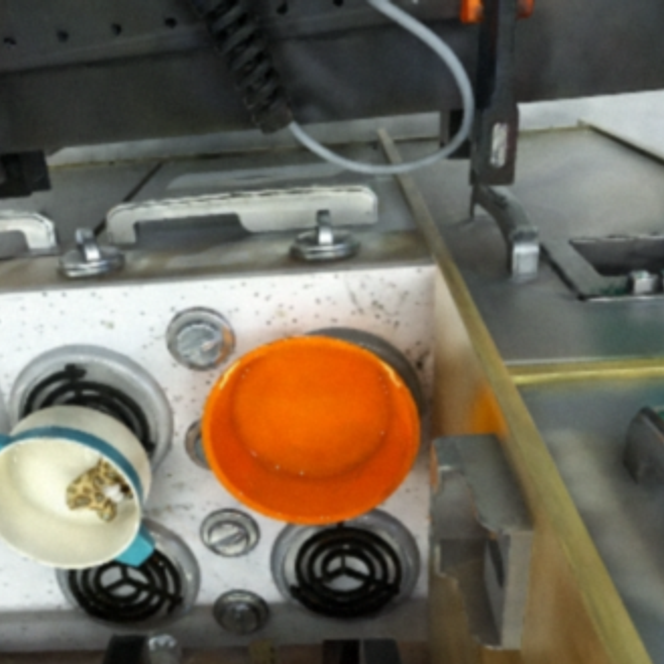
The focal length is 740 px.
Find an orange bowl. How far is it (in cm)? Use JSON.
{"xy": [311, 426], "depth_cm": 58.6}
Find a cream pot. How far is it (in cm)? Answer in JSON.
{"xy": [31, 499], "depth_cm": 62.9}
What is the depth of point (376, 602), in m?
0.682
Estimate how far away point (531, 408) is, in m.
0.358
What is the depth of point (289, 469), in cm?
60.8
